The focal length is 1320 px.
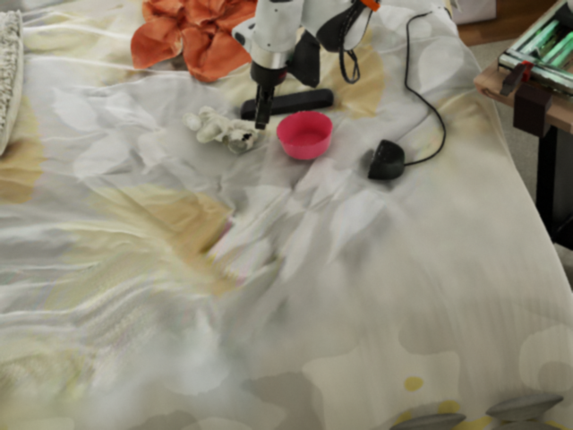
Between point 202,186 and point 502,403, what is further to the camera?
point 202,186

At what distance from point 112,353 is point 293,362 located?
0.339 metres

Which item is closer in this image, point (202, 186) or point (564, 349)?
point (564, 349)

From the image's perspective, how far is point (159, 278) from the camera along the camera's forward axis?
2.593m

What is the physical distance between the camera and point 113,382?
2434mm

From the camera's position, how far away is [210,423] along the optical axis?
8.081 ft

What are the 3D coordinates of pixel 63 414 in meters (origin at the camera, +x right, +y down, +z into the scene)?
(-0.408, 0.364, 2.414)

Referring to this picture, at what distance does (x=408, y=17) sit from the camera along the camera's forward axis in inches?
121.34

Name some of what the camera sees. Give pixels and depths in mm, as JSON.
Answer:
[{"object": "white teddy bear", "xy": [216, 123], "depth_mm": 2835}, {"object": "pinkish-red bowl", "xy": [313, 129], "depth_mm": 2839}, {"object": "black bar", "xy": [297, 106], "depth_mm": 2930}]

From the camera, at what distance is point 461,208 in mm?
2658

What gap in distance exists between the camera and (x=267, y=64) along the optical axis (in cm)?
259.8

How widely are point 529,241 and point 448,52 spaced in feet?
1.908

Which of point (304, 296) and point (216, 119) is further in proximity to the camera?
point (216, 119)

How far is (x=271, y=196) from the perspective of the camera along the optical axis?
2.717m

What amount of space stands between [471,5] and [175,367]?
2138 millimetres

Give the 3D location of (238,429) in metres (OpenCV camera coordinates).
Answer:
(-0.090, 0.402, 2.482)

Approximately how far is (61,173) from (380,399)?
2.864 feet

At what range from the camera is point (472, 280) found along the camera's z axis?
254.6cm
